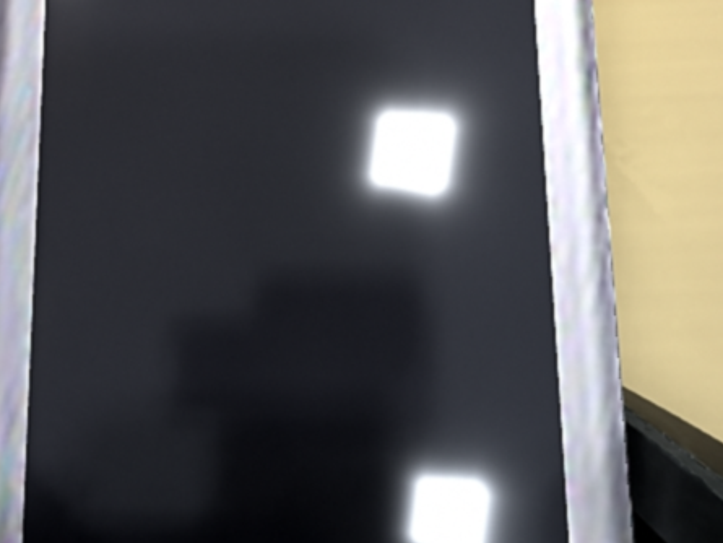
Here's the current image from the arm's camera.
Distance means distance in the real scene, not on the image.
Estimate the distance that separates point (182, 265) and point (225, 460).
Answer:
Around 2.3 cm.
How far is point (372, 402) from me, looking through this camera?
Answer:
Around 8.1 cm.
Estimate the true distance between point (301, 200) and point (372, 402).
Answer:
Around 2.5 cm.
